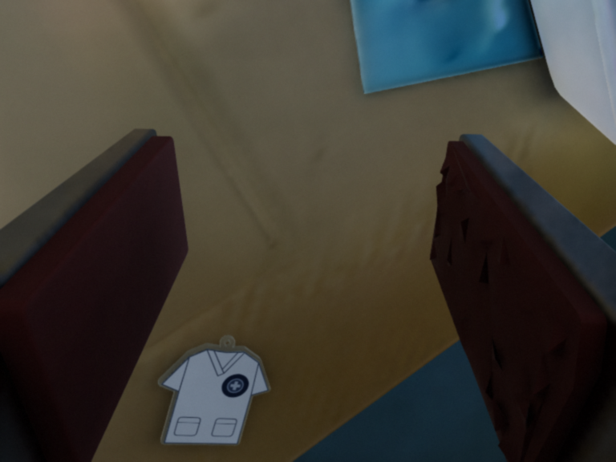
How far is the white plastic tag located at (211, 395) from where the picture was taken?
211 mm.
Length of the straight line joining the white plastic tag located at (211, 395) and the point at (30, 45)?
153 mm.
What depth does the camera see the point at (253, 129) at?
182 mm.
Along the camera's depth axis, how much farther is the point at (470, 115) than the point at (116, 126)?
46 mm.
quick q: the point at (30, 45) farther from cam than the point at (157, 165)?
Yes.
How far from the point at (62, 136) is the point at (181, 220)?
109 mm.
